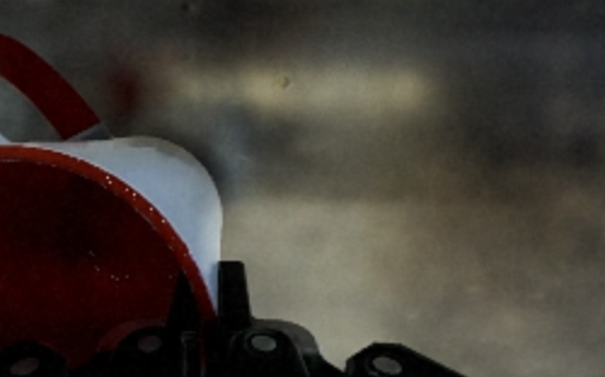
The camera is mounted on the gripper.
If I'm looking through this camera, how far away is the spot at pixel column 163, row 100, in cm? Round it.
19cm
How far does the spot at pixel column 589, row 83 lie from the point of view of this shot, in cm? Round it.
21cm
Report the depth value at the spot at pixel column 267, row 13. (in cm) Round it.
19cm
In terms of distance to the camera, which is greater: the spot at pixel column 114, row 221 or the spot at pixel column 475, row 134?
the spot at pixel column 475, row 134
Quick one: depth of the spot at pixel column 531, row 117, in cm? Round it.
21cm
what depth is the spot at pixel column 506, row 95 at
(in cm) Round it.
21cm
